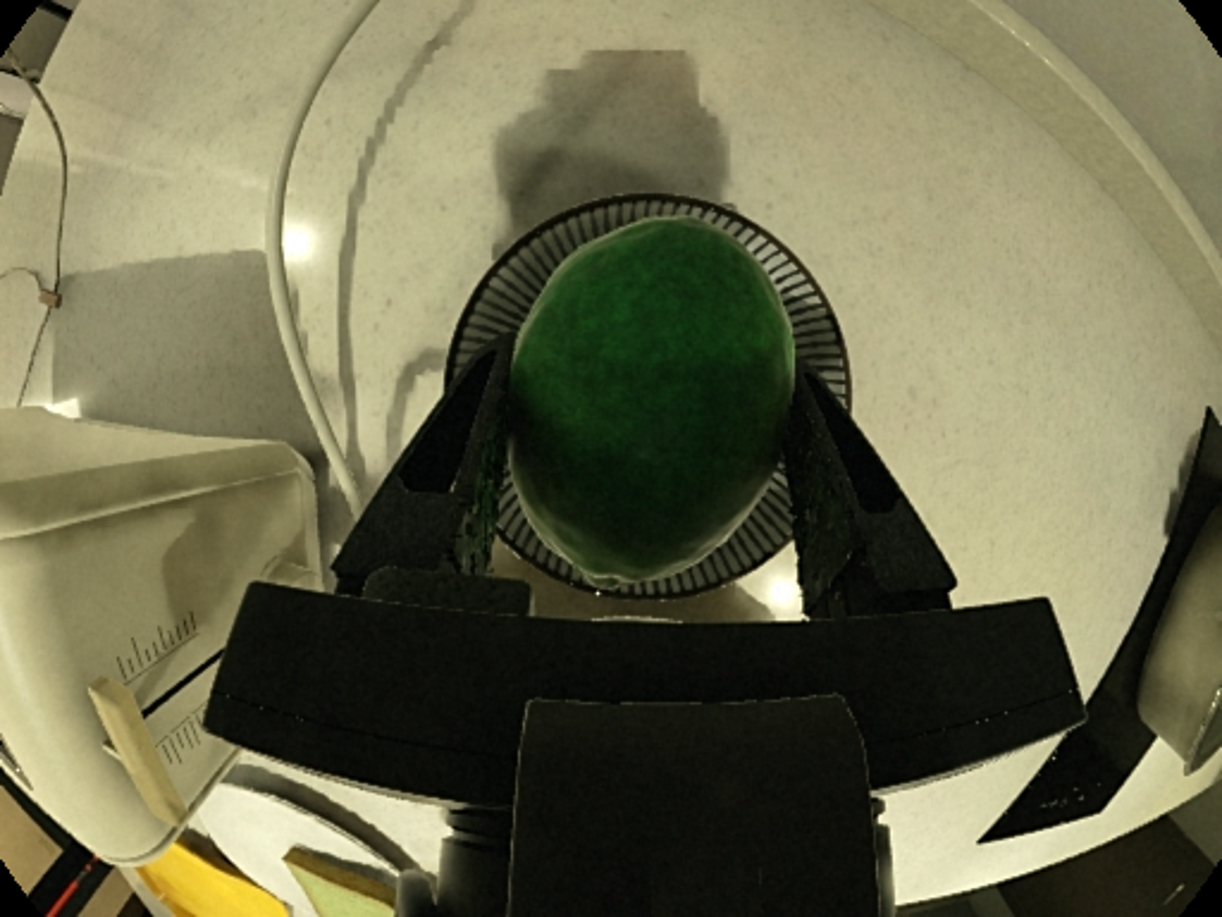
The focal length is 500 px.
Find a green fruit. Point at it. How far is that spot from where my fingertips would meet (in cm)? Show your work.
Where the fingertips would meet: at (649, 370), depth ≈ 11.6 cm
Green fruit: at (674, 399), depth ≈ 8.1 cm
Forward = object depth - fingertip depth = 8.1 - 11.6 = -3.5 cm
Right of the fingertips ≈ 0.1 cm
Down from the fingertips ≈ 1.1 cm
Straight-line distance = √(forward² + right² + down²) = √((-3.5)² + 0.1² + 1.1²) = 3.7 cm
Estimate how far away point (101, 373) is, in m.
0.180
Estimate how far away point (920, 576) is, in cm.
6.2
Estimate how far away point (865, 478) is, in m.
0.086
